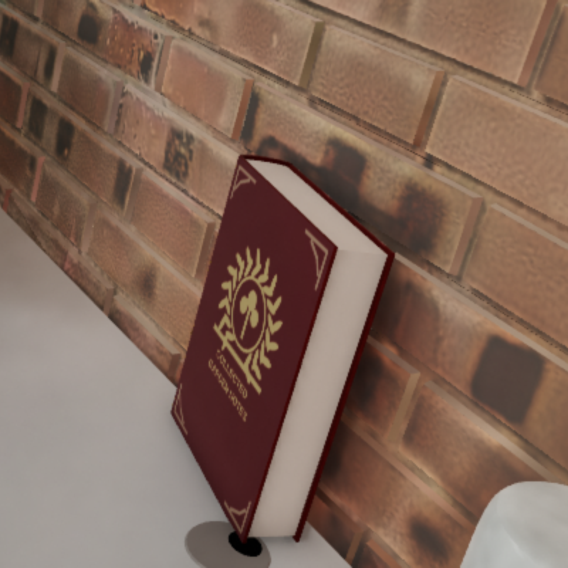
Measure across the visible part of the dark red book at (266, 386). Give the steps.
True span ~ 22.7 cm
Edge pixels: (230, 523), (320, 190)
Span in pixels = sqrt((320 - 230)**2 + (523 - 190)**2) = 345 px
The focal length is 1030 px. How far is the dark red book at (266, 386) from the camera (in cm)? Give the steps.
Depth = focal length * true span / span in pixels = 1030 * 22.7 / 345 = 67.8 cm
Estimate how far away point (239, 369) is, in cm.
68.4
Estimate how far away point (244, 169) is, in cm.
70.3
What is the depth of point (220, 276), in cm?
72.4
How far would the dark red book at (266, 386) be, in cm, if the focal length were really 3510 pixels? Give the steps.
Depth = focal length * true span / span in pixels = 3510 * 22.7 / 345 = 230.9 cm
